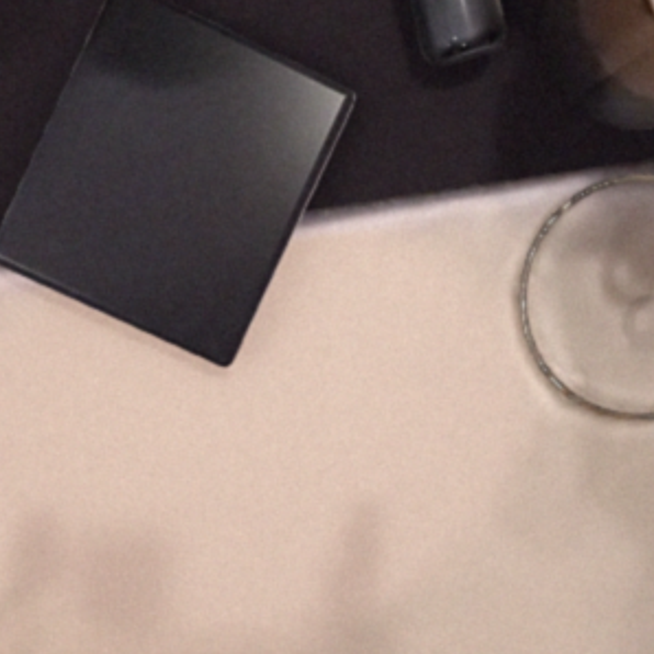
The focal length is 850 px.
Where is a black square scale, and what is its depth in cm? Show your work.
Location: (192, 126)
Opposite edges: (107, 315), (237, 35)
Span in the image = sqrt((237 - 107)^2 + (315 - 35)^2) = 309 px
True span: about 10.1 cm
Distance = focal length * true span / span in the image = 850 * 10.1 / 309 = 27.8 cm
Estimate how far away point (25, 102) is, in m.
0.29
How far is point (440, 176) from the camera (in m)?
0.30
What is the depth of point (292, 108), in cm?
28.0
